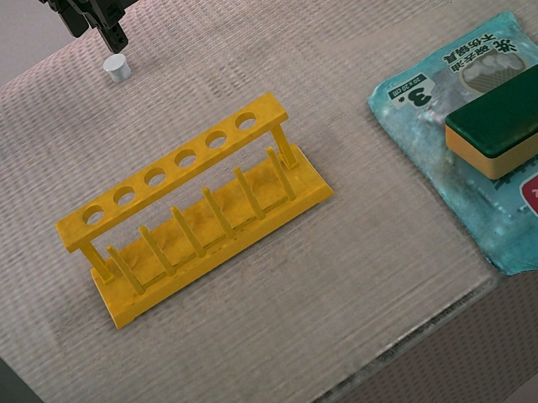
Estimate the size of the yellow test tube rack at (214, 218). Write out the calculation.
Real size: about 22.0 cm
Edges: (91, 273), (296, 145)
Size in the image = sqrt((296 - 91)^2 + (273 - 145)^2) = 242 px
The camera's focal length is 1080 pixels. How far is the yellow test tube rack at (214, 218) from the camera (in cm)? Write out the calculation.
Distance from the camera = focal length * real size / size in the image = 1080 * 22.0 / 242 = 98.2 cm
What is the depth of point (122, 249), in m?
1.01
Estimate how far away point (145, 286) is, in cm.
97.1
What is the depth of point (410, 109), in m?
1.00
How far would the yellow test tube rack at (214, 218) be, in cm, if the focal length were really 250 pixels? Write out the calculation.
Distance from the camera = focal length * real size / size in the image = 250 * 22.0 / 242 = 22.7 cm
